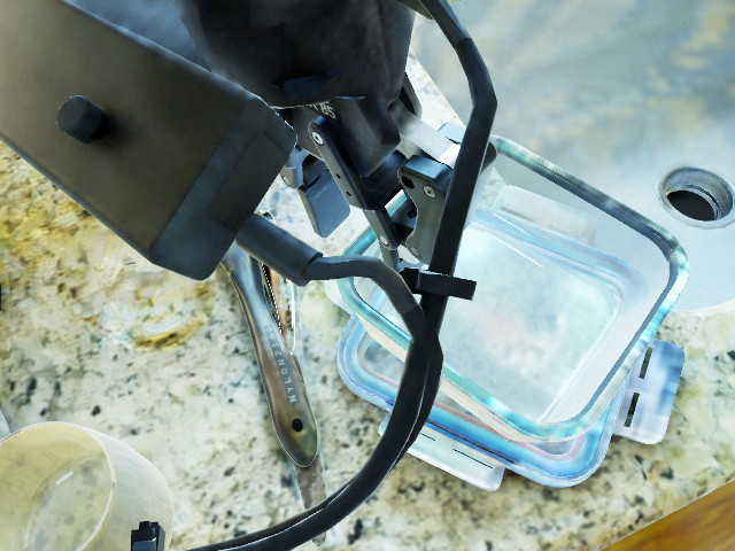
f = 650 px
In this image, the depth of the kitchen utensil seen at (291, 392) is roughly 38.7 centimeters.
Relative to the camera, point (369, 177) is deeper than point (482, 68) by 11.4 centimeters.
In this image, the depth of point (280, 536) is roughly 15.0 centimeters.
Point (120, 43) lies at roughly 13.6 centimeters from the camera.
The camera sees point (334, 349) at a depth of 41.9 centimeters.
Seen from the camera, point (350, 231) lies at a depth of 46.8 centimeters.
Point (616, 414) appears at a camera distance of 38.5 centimeters.
